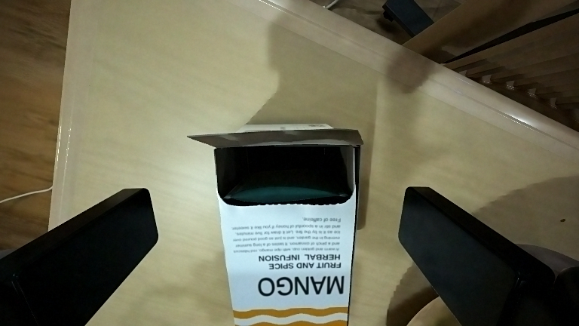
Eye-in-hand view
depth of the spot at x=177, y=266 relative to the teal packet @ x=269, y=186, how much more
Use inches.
4.4 in
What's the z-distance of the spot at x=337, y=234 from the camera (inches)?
4.3 in
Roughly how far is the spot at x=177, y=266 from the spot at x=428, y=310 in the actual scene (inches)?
9.6 in
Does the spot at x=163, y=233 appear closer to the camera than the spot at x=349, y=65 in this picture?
no
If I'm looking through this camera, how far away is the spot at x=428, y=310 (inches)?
7.8 in
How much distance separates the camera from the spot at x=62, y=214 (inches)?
8.0 in
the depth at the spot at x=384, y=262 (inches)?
8.9 in
